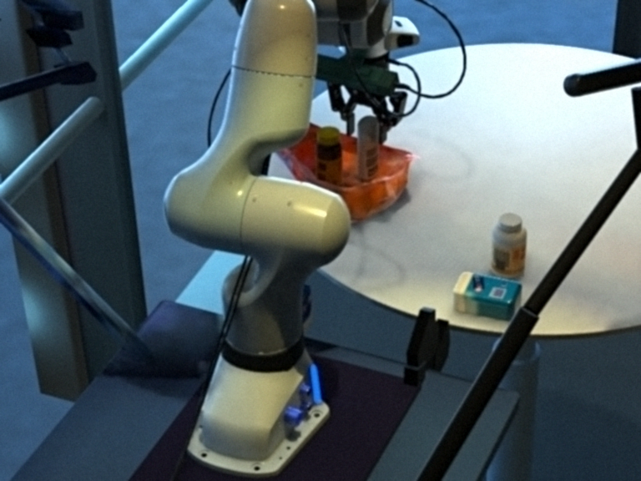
Out of pixel (182,434) and pixel (347,111), which one is the farther away?
=> pixel (347,111)
Give the 3D distance separating pixel (270,88) and the white bottle at (507,252). In feet, please. Number only.
=> 2.1
How far does the camera sit from the white bottle at (507,252) in feet? Number only.
=> 8.3
Is pixel (172,341) less than 3 feet away from where the picture was taken?
=> No.
What distance is there between pixel (413,294) and pixel (93,352) in feet? Number only.
=> 4.6
Looking at this photo, is pixel (446,311) farther from the camera than pixel (270,88)?
=> Yes.
